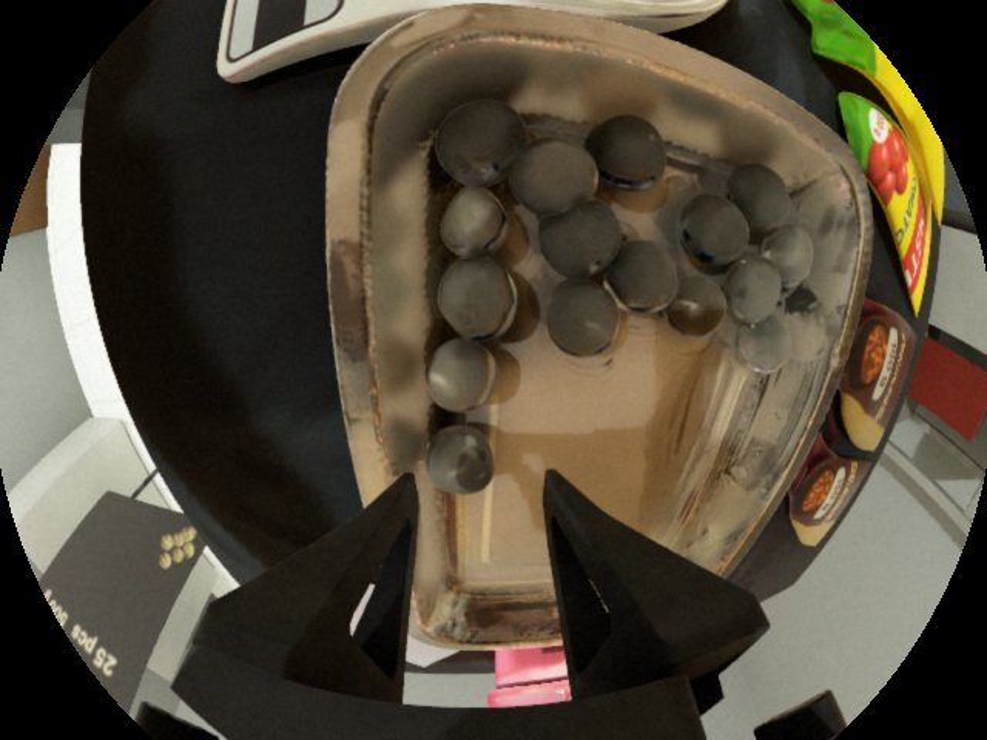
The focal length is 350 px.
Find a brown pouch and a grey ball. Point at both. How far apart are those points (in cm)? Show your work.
Brown pouch: at (833, 477), depth ≈ 16.8 cm
Grey ball: at (457, 464), depth ≈ 13.3 cm
Difference in the image plane ≈ 28.4 cm
Depth difference = 16.8 - 13.3 = 3.5 cm
Straight-line distance = √(difference in the image plane² + depth difference²) = √(28.4² + 3.5²) = 28.6 cm
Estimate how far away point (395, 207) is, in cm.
9.4
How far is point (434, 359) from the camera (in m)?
0.123
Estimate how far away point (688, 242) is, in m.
0.113
